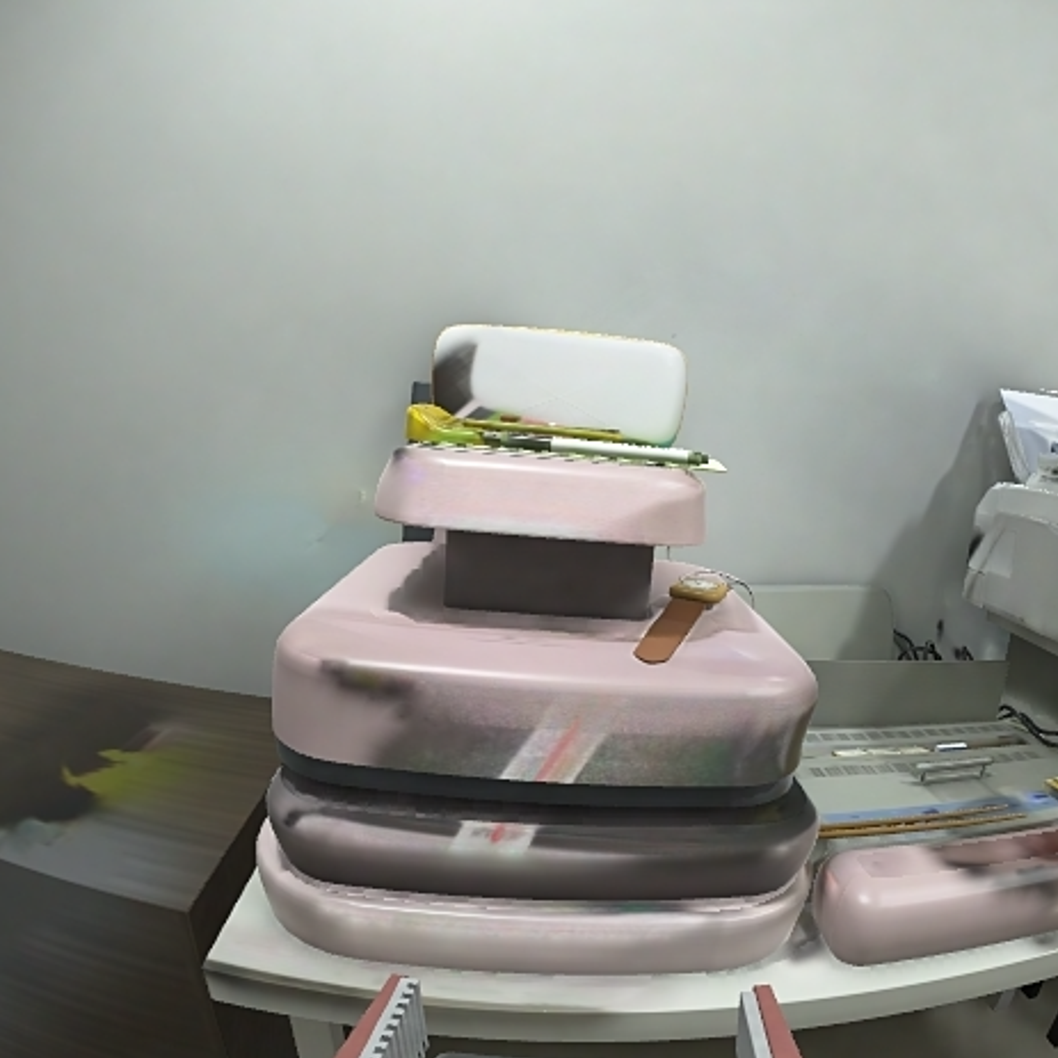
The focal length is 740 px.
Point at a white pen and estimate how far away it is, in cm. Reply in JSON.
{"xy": [560, 444], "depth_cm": 50.0}
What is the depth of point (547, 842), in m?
0.42
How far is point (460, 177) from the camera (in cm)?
87.5
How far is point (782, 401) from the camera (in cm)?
96.4
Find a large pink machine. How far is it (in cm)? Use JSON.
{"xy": [590, 832], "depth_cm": 42.7}
